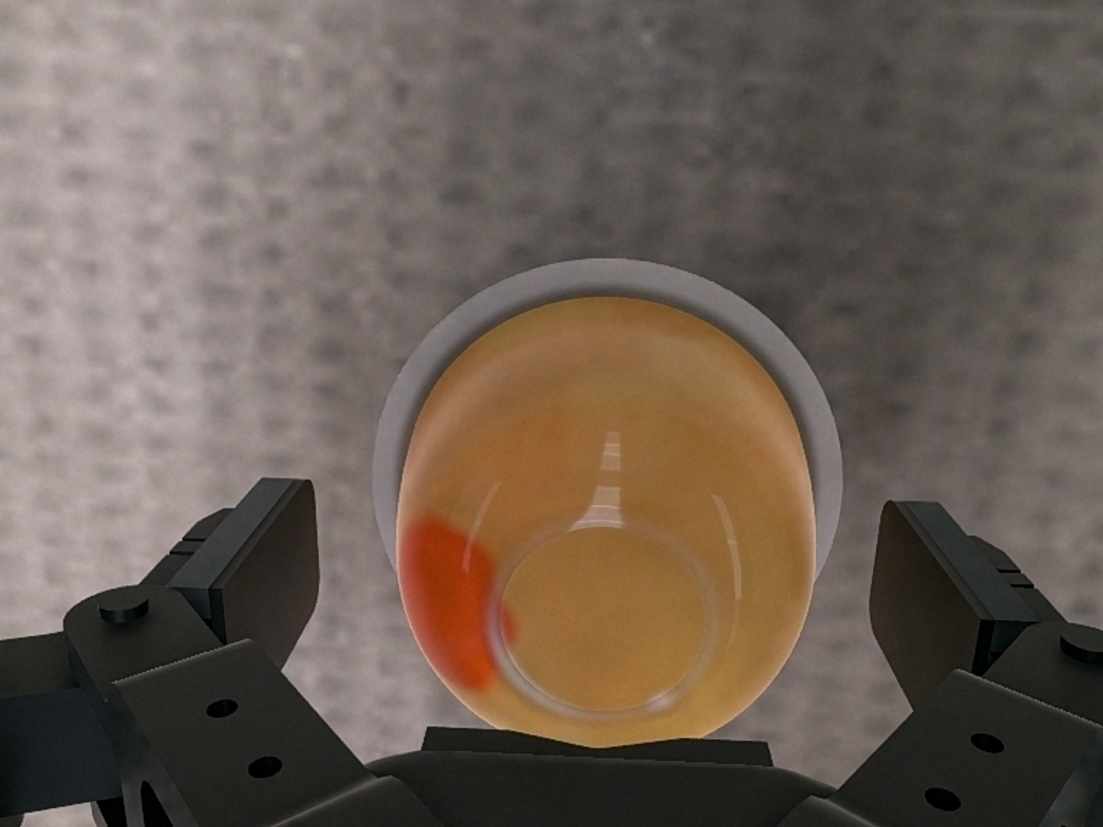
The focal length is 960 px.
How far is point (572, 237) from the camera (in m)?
0.17
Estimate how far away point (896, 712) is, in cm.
19.4
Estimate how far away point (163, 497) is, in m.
0.19
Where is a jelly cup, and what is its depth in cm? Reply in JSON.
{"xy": [684, 430], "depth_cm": 13.5}
